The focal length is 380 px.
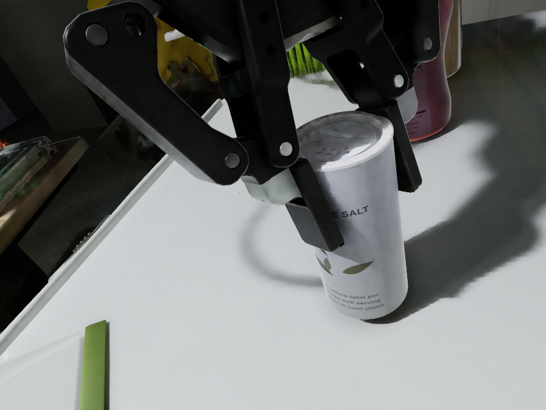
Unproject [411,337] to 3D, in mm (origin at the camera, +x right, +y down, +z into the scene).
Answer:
(64, 61, 176)

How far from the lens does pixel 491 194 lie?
0.755 ft

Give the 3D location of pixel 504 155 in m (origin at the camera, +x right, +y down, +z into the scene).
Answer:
(0.154, -0.033, 0.253)

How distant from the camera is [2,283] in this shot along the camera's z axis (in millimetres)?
588

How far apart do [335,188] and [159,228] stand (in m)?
0.208

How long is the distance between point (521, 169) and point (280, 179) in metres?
0.188

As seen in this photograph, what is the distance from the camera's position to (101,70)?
9.7 cm

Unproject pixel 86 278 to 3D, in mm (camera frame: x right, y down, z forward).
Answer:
(-138, 55, 283)

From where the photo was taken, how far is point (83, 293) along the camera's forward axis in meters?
0.271

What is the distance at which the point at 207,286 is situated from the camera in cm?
24.2

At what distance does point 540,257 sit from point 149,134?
190 millimetres

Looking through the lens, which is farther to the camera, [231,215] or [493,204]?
[231,215]

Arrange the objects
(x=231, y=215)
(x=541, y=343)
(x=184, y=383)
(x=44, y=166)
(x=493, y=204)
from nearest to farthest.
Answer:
(x=541, y=343) < (x=184, y=383) < (x=493, y=204) < (x=231, y=215) < (x=44, y=166)

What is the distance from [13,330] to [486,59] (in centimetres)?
47.0

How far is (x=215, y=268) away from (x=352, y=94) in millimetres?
147

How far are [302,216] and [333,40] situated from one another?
0.216 ft

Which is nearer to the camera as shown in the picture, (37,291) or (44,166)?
(37,291)

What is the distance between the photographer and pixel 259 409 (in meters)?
0.172

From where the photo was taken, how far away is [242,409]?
17.4 cm

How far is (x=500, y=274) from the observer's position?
0.615 feet

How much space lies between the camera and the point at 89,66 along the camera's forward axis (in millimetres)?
96

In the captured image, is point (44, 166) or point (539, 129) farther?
point (44, 166)

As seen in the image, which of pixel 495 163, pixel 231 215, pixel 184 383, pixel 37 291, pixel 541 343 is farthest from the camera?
pixel 37 291
